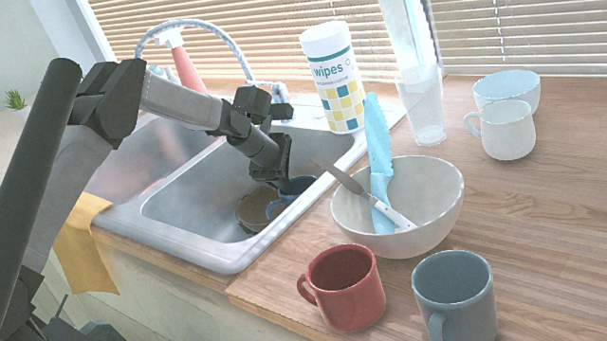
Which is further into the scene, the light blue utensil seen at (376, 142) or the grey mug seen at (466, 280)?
The light blue utensil.

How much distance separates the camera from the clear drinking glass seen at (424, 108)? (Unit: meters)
1.015 m.

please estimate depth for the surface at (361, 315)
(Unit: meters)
0.714 m.

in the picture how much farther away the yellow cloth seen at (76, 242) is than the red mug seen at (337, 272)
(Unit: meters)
0.422 m.

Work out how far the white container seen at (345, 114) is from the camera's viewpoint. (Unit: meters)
1.161 m.

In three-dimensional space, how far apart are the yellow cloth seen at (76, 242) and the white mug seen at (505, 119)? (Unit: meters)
0.897 m.

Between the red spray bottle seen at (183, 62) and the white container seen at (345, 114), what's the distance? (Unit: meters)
0.538 m.

